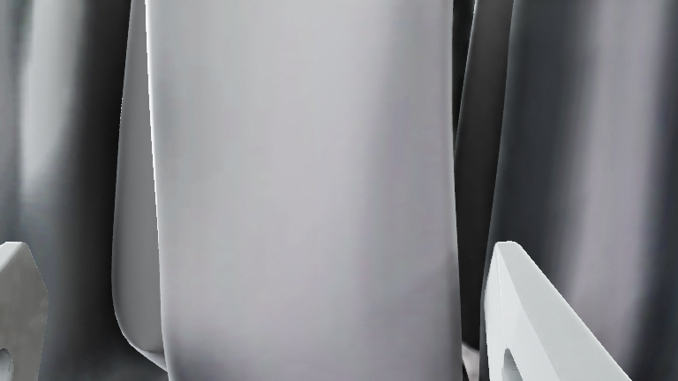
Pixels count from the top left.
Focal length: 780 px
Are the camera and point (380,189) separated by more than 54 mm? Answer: yes
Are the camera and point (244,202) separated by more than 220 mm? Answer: no
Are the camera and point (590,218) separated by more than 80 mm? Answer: yes
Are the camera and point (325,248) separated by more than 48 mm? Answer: yes
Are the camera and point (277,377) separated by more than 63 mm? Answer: yes
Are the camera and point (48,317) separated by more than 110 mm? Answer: yes
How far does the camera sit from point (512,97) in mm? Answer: 162
